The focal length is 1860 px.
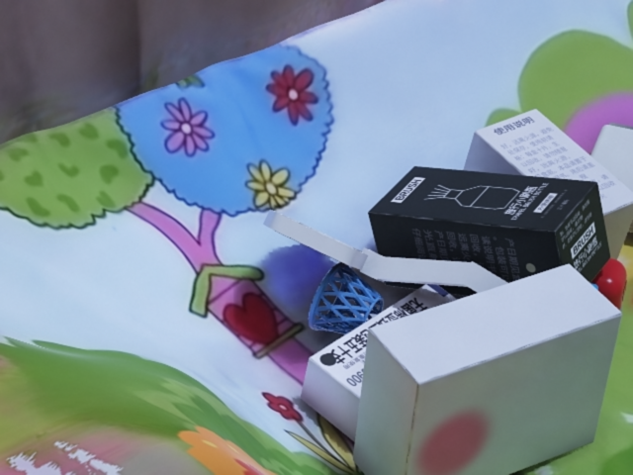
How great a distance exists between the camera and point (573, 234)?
0.714 m

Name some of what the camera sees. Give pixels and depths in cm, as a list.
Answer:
- large white box [552, 341]: 64.6 cm

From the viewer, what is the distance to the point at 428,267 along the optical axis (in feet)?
2.345

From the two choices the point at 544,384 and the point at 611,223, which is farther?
the point at 611,223

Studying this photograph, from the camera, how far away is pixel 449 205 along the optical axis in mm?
738

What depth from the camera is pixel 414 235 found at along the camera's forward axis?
741mm

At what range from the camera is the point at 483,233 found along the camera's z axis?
0.721 meters

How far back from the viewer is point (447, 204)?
0.739 metres

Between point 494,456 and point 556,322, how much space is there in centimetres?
5.5

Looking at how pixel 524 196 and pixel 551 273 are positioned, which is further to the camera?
pixel 524 196

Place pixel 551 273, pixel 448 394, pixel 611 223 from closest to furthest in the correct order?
pixel 448 394
pixel 551 273
pixel 611 223

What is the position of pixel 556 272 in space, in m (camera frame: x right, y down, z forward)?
(0.087, 0.013, 0.675)

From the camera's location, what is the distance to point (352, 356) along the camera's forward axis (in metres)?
0.699

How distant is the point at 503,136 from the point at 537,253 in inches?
3.68

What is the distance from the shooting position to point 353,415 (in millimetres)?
690

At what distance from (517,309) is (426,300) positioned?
7.9 cm

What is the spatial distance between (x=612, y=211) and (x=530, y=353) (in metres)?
0.142

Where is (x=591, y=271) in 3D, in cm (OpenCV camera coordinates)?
(10.8, 1.3, 73.1)
